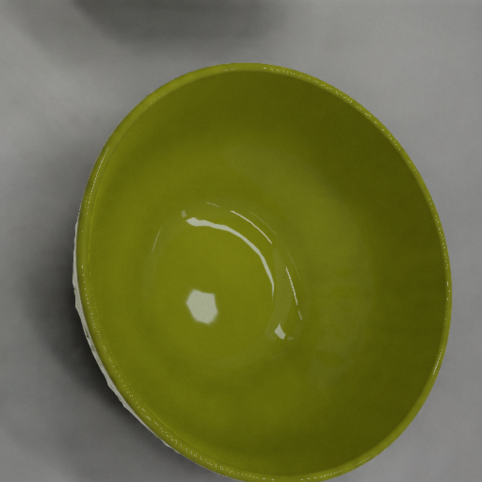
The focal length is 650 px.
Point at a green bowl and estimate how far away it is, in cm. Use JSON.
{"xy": [312, 334], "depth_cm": 21.9}
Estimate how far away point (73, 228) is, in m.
0.203
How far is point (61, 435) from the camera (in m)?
0.190
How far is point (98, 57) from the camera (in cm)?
21.7
